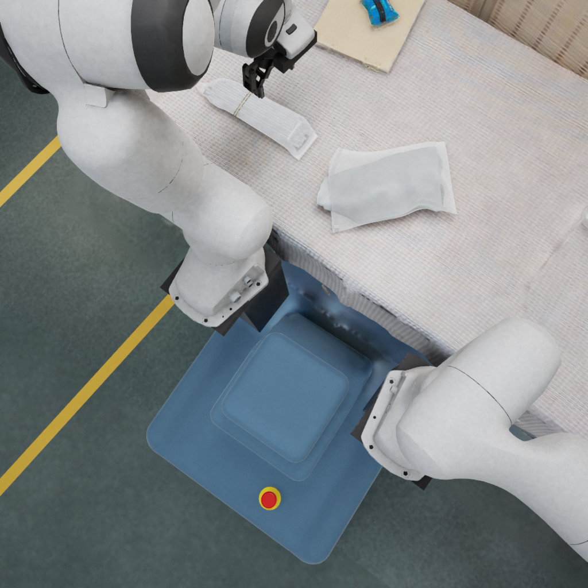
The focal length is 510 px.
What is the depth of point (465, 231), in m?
1.116
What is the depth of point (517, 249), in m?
1.101
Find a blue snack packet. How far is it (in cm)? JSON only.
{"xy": [379, 16], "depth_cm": 121.5}
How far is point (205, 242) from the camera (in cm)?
75.2
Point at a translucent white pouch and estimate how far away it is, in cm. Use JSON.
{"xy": [402, 171], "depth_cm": 106.2}
